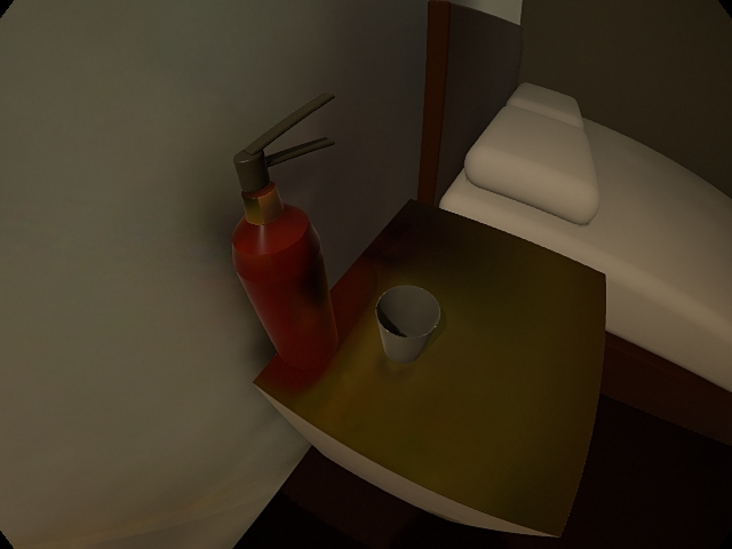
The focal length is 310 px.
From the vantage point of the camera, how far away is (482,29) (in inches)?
24.24

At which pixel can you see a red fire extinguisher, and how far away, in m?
(267, 240), 0.226 m

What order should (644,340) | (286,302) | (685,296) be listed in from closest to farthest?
1. (286,302)
2. (685,296)
3. (644,340)

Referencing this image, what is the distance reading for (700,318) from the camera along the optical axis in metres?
0.48

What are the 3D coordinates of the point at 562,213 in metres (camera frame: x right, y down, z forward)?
(0.506, -0.158, 0.672)

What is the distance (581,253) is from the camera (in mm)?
638

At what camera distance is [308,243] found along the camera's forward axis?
0.25 m

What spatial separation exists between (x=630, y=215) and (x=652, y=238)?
112 mm

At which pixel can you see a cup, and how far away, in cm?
(402, 341), 31.0 cm

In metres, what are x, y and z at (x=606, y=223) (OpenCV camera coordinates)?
(0.701, -0.148, 0.696)

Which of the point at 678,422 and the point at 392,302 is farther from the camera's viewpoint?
the point at 678,422

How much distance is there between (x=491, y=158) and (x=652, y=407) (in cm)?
110.0

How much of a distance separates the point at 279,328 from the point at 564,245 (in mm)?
697

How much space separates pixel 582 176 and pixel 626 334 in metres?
0.48

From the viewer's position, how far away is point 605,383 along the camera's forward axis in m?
0.80

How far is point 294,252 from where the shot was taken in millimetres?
236

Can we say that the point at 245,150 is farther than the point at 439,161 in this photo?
No

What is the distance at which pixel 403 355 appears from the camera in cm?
34.2

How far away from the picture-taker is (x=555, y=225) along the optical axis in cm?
68.4
